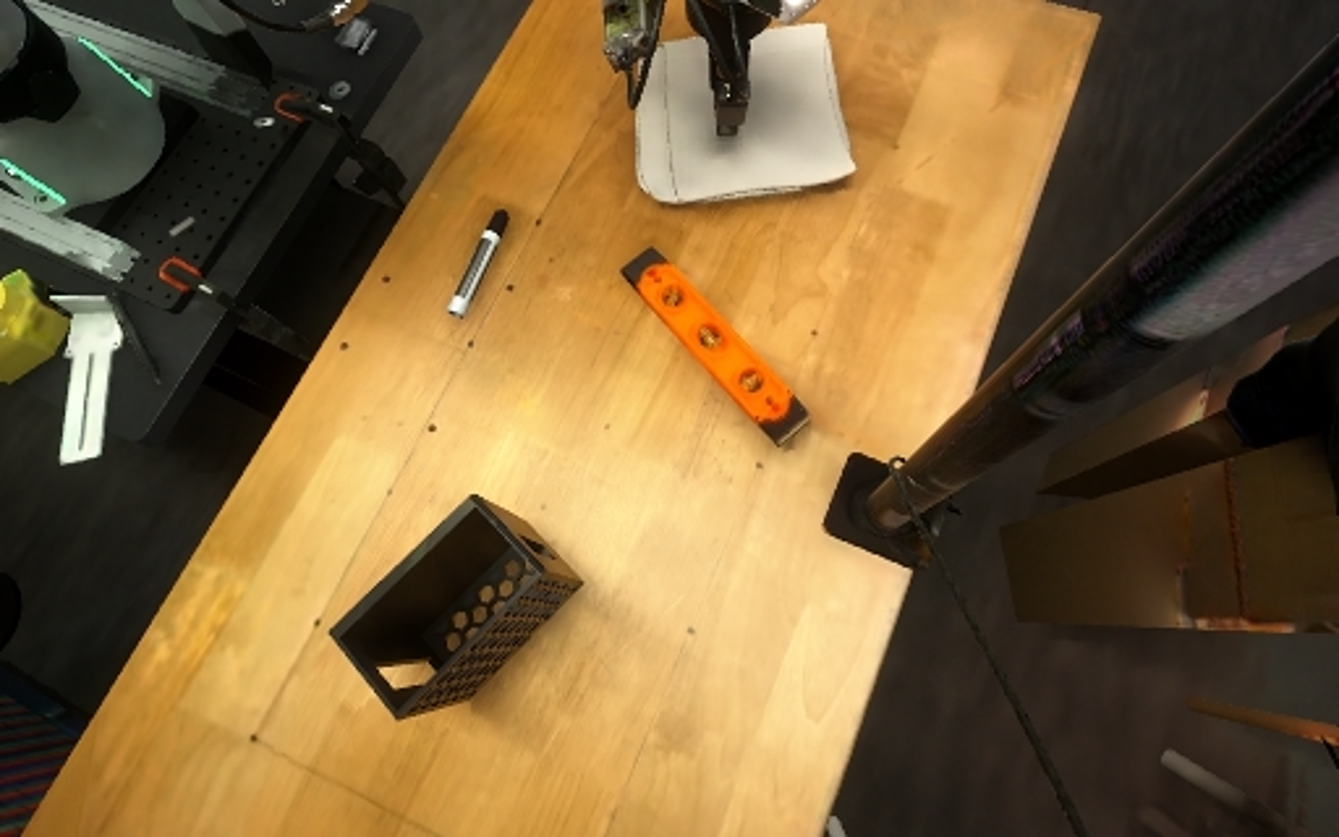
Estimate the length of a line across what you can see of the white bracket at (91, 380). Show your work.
Physical span ≈ 17.1 cm
Edges: (86, 295), (96, 457)
Span in pixels = √((96 − 86)² + (457 − 295)²) = 162 px
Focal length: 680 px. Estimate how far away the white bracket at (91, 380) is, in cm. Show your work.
Depth = focal length × physical span / span in pixels = 680 × 17.1 / 162 = 71.8 cm
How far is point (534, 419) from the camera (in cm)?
63.6
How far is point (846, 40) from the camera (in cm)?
73.6
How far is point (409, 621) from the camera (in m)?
0.534
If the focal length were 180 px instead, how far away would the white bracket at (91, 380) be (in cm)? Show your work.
Depth = focal length × physical span / span in pixels = 180 × 17.1 / 162 = 19.0 cm
